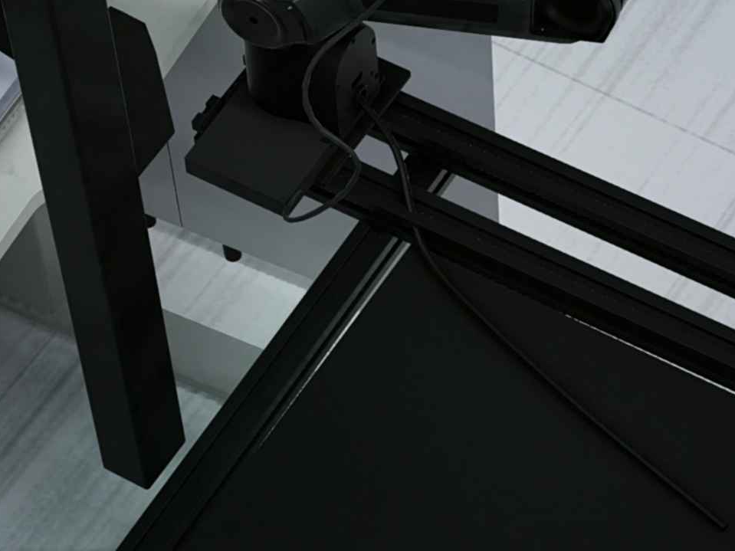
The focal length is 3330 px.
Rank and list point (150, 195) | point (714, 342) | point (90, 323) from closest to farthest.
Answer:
point (90, 323) < point (714, 342) < point (150, 195)

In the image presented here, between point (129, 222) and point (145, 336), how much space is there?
12.1 cm

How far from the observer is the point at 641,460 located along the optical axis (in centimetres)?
231.9

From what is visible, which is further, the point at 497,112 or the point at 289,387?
the point at 497,112

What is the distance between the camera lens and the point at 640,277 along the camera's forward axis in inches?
131.23

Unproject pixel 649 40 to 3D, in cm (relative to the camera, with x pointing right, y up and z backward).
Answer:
(29.8, 24.8, -351.3)

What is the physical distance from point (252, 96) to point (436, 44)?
449 millimetres

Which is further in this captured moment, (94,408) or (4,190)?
(4,190)

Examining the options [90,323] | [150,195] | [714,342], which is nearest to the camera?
[90,323]

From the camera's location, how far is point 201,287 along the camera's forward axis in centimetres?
335.1

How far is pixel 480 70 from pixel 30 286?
2.003 ft

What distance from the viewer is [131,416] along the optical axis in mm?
2267

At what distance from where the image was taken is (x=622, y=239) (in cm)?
243.5

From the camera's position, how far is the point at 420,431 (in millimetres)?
2352

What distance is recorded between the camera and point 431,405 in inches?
93.08

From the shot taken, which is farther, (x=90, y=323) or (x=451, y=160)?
(x=451, y=160)

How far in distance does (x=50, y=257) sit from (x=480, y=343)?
94.1 cm

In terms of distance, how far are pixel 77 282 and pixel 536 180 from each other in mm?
429

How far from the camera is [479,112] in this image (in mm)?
2941

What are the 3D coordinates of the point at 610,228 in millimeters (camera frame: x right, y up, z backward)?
(178, 34, -2441)

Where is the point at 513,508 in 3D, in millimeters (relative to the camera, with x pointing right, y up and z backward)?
(102, -162, -2310)

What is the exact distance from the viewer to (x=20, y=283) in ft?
10.781

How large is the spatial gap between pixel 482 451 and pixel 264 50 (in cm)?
33.3
